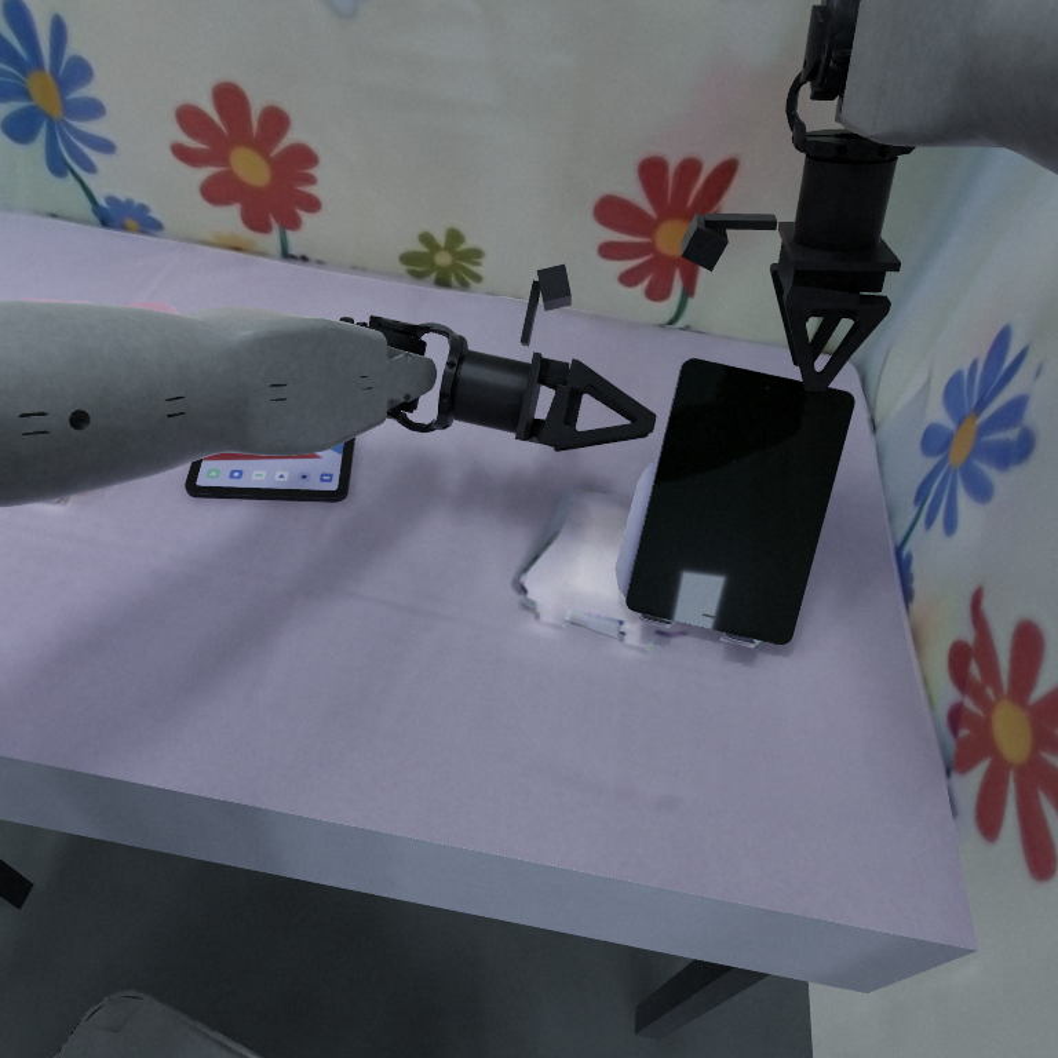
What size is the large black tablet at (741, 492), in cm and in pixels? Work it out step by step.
Physical size ≈ 20.6 cm
Endpoints: (709, 629), (770, 374)
Size in pixels = √((770 − 709)² + (629 − 374)²) = 262 px
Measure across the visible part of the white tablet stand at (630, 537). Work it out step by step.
Physical size ≈ 10.5 cm
Endpoints: (618, 589), (648, 463)
Size in pixels = √((648 − 618)² + (589 − 463)²) = 130 px
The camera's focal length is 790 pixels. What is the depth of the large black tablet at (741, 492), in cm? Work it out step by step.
Depth = focal length × physical size / size in pixels = 790 × 20.6 / 262 = 62.1 cm
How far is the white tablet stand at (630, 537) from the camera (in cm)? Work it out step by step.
Depth = focal length × physical size / size in pixels = 790 × 10.5 / 130 = 63.8 cm
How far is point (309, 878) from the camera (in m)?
0.64
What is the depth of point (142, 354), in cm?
42.5
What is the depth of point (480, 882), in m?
0.57
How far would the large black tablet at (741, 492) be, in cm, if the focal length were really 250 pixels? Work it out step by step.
Depth = focal length × physical size / size in pixels = 250 × 20.6 / 262 = 19.7 cm
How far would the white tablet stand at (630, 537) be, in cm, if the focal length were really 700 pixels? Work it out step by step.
Depth = focal length × physical size / size in pixels = 700 × 10.5 / 130 = 56.5 cm
